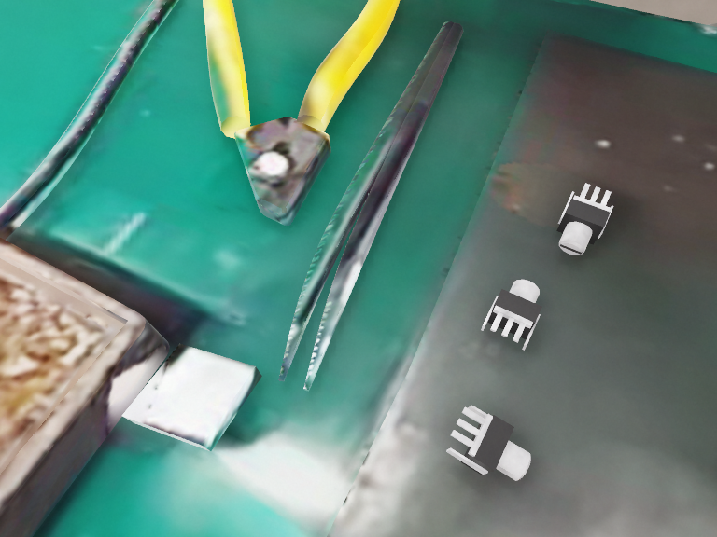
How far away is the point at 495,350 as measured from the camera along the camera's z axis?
0.126 m

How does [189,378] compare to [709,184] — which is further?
[709,184]

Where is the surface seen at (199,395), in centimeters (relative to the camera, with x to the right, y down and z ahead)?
(-3.6, 2.9, 12.0)

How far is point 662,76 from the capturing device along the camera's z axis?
6.56 inches

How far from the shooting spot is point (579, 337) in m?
0.126

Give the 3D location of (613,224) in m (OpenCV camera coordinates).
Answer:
(0.067, -0.012, 0.141)

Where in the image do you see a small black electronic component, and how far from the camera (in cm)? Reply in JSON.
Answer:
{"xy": [485, 447], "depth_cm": 10.5}

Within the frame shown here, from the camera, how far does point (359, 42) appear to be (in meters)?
0.171

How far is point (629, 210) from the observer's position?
14.3 cm

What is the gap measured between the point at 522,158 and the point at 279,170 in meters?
0.070

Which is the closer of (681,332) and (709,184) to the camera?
(681,332)

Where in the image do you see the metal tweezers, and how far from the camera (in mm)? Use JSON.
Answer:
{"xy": [372, 193], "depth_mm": 146}

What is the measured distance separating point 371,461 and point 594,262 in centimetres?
7.4

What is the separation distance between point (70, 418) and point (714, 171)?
0.172m

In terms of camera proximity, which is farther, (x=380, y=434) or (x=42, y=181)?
(x=42, y=181)

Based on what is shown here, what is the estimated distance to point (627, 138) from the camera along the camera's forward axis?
0.509 ft

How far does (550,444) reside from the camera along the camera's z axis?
0.114m

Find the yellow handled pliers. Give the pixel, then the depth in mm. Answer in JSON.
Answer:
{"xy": [304, 147], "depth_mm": 154}

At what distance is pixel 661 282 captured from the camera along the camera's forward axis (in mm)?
131

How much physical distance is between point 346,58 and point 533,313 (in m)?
0.100

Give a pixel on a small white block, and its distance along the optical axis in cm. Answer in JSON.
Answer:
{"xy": [179, 409], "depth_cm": 11.8}

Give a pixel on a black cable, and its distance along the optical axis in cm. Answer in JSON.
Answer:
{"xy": [79, 128], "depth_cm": 16.6}
